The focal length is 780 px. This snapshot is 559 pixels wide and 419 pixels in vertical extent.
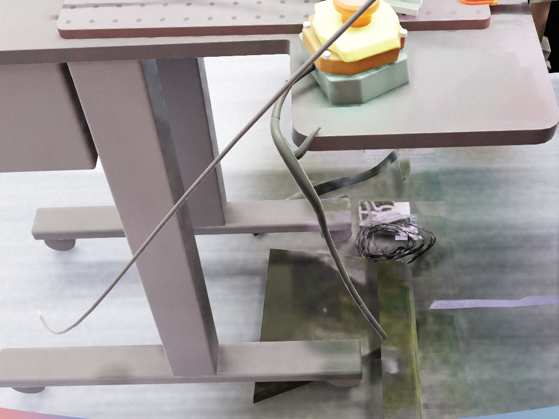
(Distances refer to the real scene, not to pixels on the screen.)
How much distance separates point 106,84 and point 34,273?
0.93 m

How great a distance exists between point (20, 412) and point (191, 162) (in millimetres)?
1452

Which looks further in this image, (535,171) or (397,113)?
(535,171)

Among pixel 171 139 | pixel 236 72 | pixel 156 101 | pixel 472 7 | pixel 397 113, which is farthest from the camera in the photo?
pixel 236 72

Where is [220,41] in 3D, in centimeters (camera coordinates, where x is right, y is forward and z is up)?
(-6.1, 81.1, 17.5)

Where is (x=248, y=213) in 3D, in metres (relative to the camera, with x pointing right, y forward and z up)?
(-0.064, 1.626, -0.007)

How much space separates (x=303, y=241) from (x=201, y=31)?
0.93 metres

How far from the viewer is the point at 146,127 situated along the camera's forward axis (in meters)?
0.91

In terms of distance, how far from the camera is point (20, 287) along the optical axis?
1.66m

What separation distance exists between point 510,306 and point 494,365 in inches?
5.50

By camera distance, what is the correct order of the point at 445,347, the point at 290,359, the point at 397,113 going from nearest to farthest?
the point at 397,113, the point at 290,359, the point at 445,347

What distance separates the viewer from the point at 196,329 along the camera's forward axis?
49.79 inches

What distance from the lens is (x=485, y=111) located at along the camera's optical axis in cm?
72.5

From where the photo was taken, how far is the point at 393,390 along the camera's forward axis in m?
1.36

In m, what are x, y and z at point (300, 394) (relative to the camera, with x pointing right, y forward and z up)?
(0.040, 1.468, -0.349)

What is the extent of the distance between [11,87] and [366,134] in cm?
41.4

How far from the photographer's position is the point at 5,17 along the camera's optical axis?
0.86 m

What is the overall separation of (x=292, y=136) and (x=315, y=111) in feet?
0.11

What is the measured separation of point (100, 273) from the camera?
65.80 inches

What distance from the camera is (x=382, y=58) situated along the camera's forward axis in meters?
0.72

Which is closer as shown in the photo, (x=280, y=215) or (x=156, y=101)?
(x=156, y=101)

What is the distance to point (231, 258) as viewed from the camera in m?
1.68

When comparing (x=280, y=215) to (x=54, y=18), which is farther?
(x=280, y=215)
